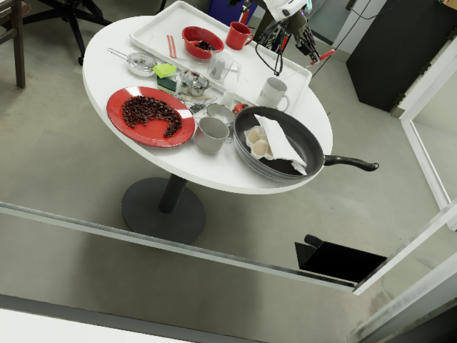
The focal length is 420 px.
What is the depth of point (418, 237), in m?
1.124
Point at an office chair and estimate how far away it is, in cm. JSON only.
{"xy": [61, 9], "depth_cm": 250.7}
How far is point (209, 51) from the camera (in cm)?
151.6
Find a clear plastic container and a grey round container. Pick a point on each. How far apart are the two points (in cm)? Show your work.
Clear plastic container: pixel (222, 70), depth ≈ 147.3 cm
Grey round container: pixel (205, 139), depth ≈ 120.5 cm
Difference in the image plane ≈ 26.4 cm
Depth difference = 147.3 - 120.5 = 26.8 cm
Total distance = √(difference in the image plane² + depth difference²) = √(26.4² + 26.8²) = 37.6 cm
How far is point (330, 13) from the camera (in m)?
1.955
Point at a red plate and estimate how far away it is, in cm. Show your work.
Location: (155, 131)
Edges: (107, 102), (194, 131)
Apparent size = √((194 - 107)² + (131 - 102)²) = 92 px
Physical size ≈ 25.8 cm
Distance = focal length · physical size / apparent size = 420 · 25.8 / 92 = 117.8 cm
